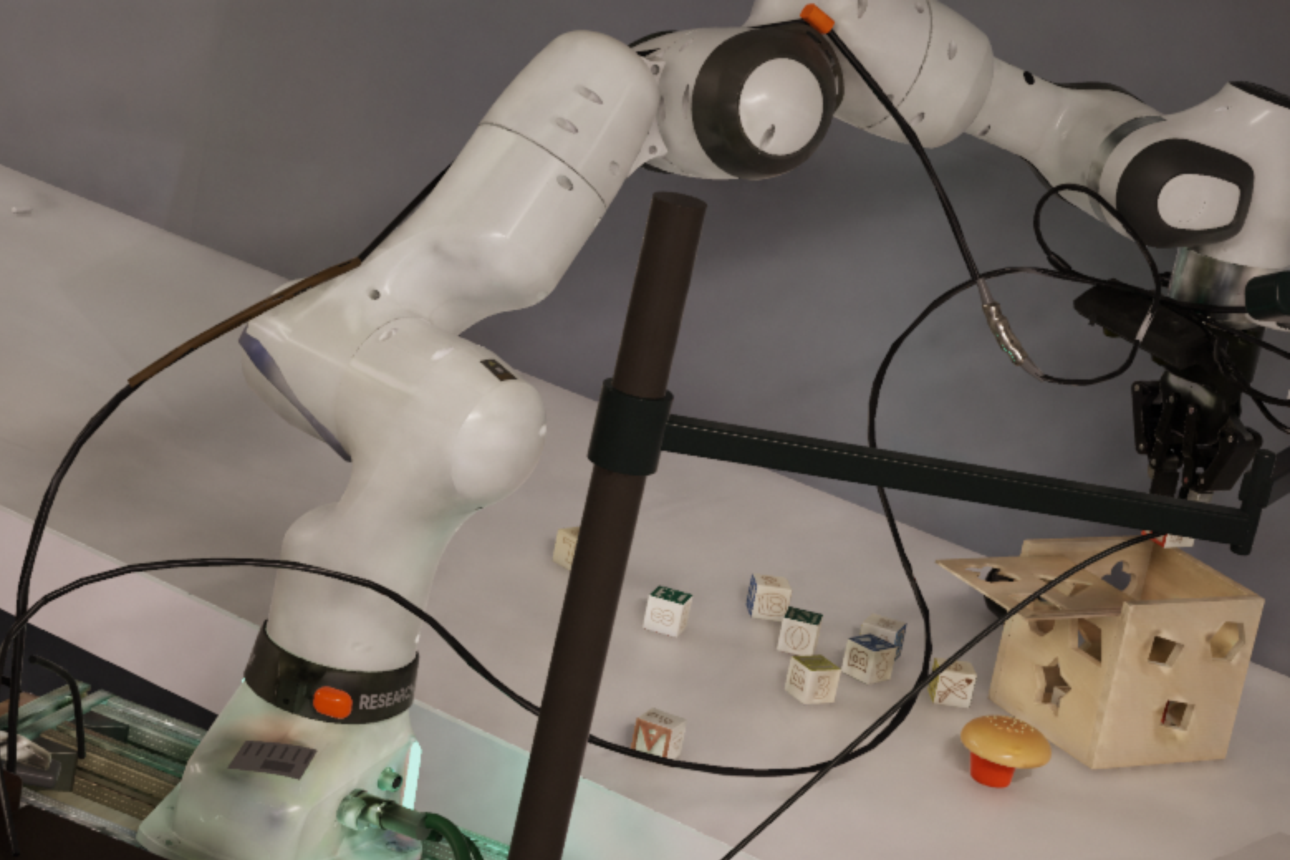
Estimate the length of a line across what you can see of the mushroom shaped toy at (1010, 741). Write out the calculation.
Real size ≈ 7.0 cm
Endpoints: (963, 726), (1051, 755)
Size in the image = √((1051 − 963)² + (755 − 726)²) = 93 px
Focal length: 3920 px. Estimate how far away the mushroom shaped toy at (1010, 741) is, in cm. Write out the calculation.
Depth = focal length × real size / size in the image = 3920 × 7.0 / 93 = 295.1 cm
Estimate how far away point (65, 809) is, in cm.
281.6
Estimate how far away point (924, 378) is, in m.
3.577
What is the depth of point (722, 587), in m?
3.368
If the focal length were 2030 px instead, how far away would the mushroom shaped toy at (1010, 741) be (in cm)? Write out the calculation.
Depth = focal length × real size / size in the image = 2030 × 7.0 / 93 = 152.8 cm
